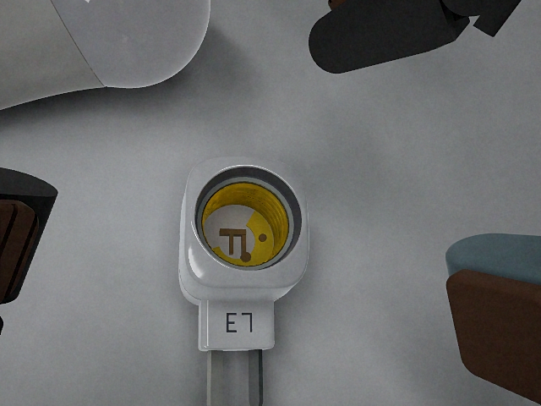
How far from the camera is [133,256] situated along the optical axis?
0.170m

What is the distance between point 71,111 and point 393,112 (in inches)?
5.36

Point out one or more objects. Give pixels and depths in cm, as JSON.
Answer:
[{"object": "white bulb socket", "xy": [221, 227], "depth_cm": 16.5}]

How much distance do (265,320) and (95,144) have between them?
0.306 ft

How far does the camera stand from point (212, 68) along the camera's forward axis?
202mm

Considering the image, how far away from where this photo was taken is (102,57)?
0.152m

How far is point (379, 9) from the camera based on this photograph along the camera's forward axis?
0.085m

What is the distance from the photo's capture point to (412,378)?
17.6cm

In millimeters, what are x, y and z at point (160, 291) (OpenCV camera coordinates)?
(-39, 31, 168)

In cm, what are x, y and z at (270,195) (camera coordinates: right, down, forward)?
(0.0, -0.2, 15.1)

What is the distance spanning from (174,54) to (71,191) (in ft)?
0.205

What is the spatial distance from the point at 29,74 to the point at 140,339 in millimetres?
95

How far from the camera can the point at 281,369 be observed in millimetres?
167

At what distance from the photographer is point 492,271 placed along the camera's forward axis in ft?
0.236

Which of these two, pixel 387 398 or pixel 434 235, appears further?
pixel 434 235

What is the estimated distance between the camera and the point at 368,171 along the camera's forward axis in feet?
0.660

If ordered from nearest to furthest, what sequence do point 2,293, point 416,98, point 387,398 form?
1. point 2,293
2. point 387,398
3. point 416,98

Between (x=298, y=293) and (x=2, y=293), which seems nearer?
(x=2, y=293)
